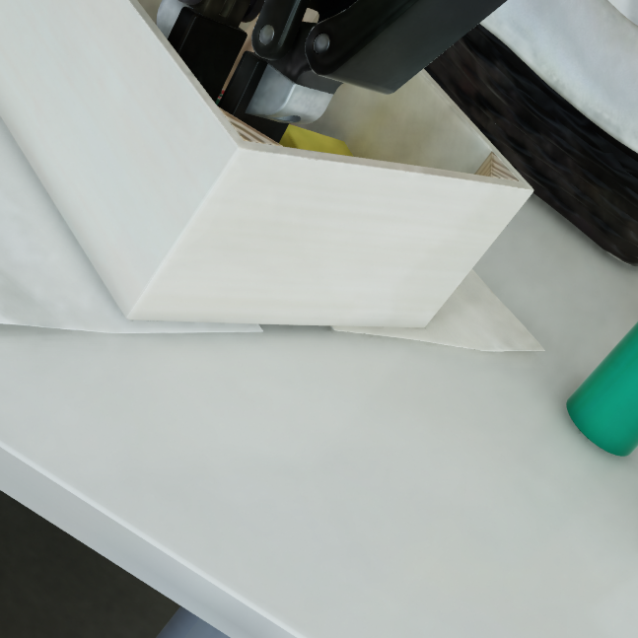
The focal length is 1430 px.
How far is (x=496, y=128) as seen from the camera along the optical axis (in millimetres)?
645

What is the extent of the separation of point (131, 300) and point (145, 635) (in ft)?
3.430

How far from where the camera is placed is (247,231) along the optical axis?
388mm

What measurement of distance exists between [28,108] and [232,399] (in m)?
0.109

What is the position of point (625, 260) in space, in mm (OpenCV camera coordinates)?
(136, -26, 647)

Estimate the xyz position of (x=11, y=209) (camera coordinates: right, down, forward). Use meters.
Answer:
(-0.086, -0.031, 0.397)

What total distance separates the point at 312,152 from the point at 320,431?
8.0cm

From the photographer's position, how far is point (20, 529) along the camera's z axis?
1.386 m

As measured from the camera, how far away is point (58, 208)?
1.347 ft

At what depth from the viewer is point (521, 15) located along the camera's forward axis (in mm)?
617

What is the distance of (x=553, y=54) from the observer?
617 mm

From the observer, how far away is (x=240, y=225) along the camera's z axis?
384mm

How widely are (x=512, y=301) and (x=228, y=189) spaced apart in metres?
0.207

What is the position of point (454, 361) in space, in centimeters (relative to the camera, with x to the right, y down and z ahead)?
(4.5, 1.4, 48.6)

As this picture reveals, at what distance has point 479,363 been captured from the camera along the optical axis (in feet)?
1.626

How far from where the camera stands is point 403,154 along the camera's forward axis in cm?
48.9
